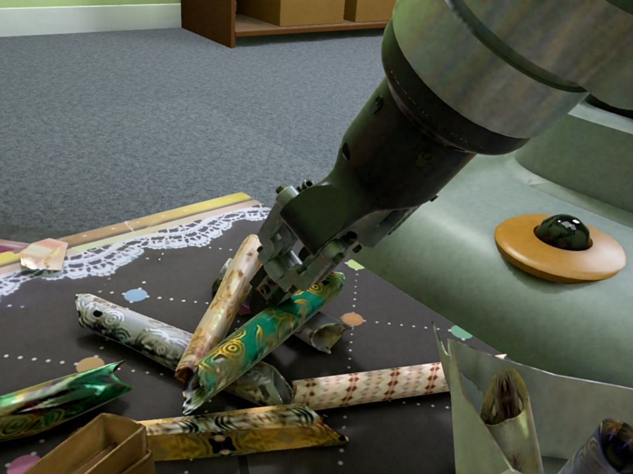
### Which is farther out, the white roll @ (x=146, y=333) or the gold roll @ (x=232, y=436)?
The white roll.

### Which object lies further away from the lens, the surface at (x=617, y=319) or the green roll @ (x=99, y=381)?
The surface at (x=617, y=319).

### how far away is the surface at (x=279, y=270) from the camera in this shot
30.3 centimeters.

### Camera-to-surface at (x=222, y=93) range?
164.8 centimeters.

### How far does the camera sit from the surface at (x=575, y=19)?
17.6 centimeters.

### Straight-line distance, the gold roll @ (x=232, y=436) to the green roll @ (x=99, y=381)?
6.8 centimeters.

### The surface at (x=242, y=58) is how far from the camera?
199.9 centimeters.

